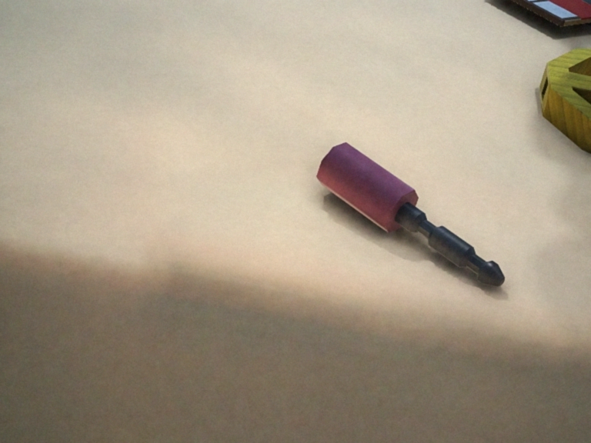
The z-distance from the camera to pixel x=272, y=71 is 371 millimeters.
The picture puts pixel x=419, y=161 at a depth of 335 millimeters.
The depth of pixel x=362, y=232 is 294 millimeters.
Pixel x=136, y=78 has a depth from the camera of 348 millimeters.
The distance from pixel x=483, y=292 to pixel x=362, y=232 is 35 millimeters.
